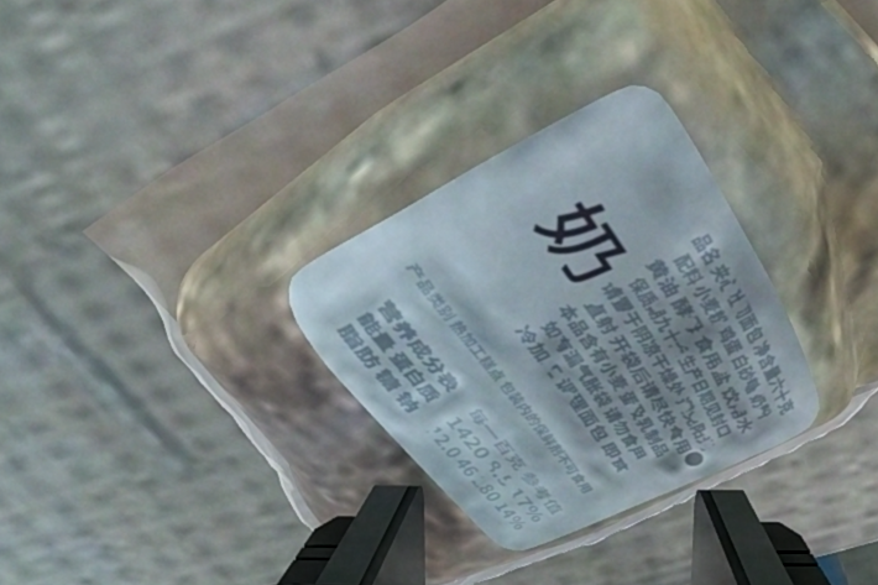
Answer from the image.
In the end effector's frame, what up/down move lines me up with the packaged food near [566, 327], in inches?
1.3 in up.
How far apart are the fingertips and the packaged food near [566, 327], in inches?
1.4 in.
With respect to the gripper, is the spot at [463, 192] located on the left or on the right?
Left.
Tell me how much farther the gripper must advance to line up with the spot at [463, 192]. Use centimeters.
0.7 cm.
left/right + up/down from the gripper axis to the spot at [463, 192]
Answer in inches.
0.5 in left, 2.1 in up.
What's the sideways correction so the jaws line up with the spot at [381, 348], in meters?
0.028 m left.
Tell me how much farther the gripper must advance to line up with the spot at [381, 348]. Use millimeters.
16 mm.
